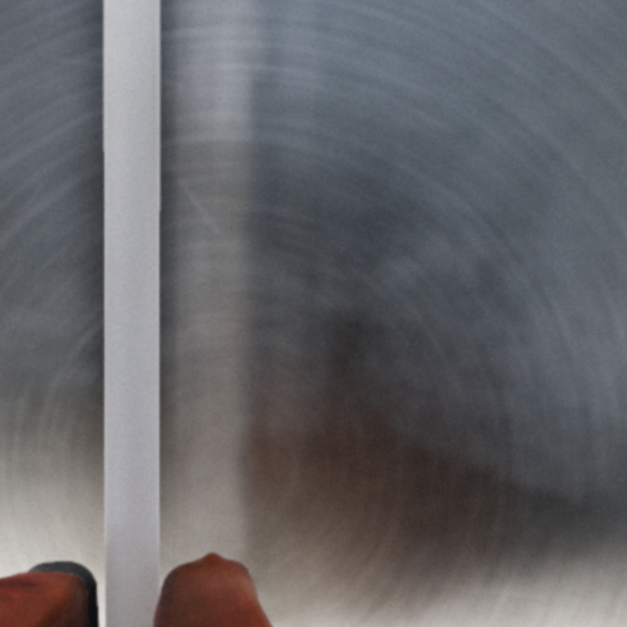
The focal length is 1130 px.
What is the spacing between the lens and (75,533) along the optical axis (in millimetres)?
127

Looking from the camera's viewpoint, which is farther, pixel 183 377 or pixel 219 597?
pixel 183 377

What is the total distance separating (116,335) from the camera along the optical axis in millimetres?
101

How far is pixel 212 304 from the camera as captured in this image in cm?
12.5

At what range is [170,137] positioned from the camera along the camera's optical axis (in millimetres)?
125

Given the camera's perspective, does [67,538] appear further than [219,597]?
Yes

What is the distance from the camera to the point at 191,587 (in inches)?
3.69

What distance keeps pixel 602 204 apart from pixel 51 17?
6.4cm

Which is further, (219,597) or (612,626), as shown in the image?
(612,626)

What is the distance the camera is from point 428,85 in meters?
0.123

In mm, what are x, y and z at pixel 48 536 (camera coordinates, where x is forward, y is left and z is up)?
(127, 30, -25)

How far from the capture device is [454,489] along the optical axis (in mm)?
124

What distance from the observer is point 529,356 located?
0.402ft

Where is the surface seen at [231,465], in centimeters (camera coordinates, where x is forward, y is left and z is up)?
(12.5, 0.9, -1.7)

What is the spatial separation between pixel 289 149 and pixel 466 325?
0.027m

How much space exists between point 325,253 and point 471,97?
0.076 ft

